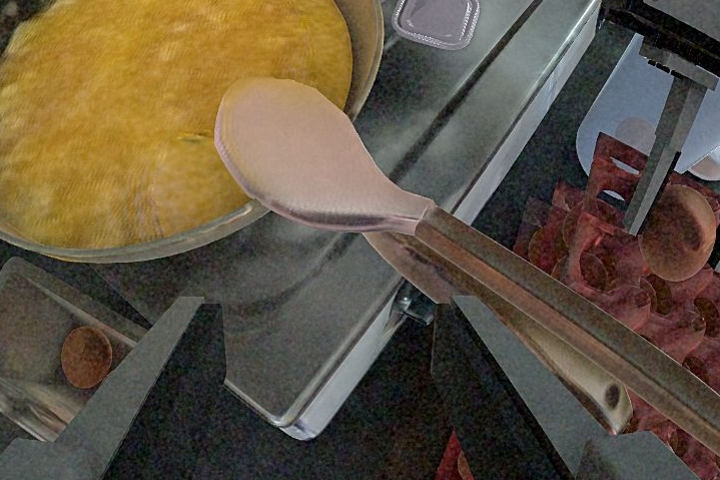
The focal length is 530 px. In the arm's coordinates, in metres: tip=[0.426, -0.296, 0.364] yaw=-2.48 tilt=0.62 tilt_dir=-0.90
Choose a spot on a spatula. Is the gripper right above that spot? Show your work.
Spatula: pixel (295, 142)
Going straight down, the gripper lands at: (325, 423)
Gap right in the image ≈ -0.013 m
Gap up in the image ≈ 0.118 m
Image right, in the arm's axes = (cos(yaw), sin(yaw)) = (cos(-2.48), sin(-2.48)) = (-0.789, -0.614)
Image up, in the arm's axes = (-sin(yaw), cos(yaw)) = (0.614, -0.789)
Move = gap right * image right + gap up * image up = -0.013 * (-0.789, -0.614) + 0.118 * (0.614, -0.789) = (0.083, -0.085) m
Target = tip + move = (0.426, -0.296) + (0.083, -0.085) = (0.509, -0.381) m
Distance to move = sqrt(0.083^2 + (-0.085)^2) = 0.119 m
Lined up (within 0.02 m)? 0.119 >= 0.02, so no
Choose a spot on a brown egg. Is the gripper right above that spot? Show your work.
Brown egg: pixel (672, 221)
Going straight down, the gripper lands at: (325, 423)
Gap right in the image ≈ 0.158 m
Gap up in the image ≈ 0.070 m
Image right, in the arm's axes = (cos(yaw), sin(yaw)) = (cos(-2.48), sin(-2.48)) = (-0.789, -0.614)
Image up, in the arm's axes = (-sin(yaw), cos(yaw)) = (0.614, -0.789)
Move = gap right * image right + gap up * image up = 0.158 * (-0.789, -0.614) + 0.070 * (0.614, -0.789) = (-0.082, -0.152) m
Target = tip + move = (0.426, -0.296) + (-0.082, -0.152) = (0.344, -0.448) m
Distance to move = sqrt((-0.082)^2 + (-0.152)^2) = 0.173 m
Lined up (within 0.02 m)? 0.173 >= 0.02, so no
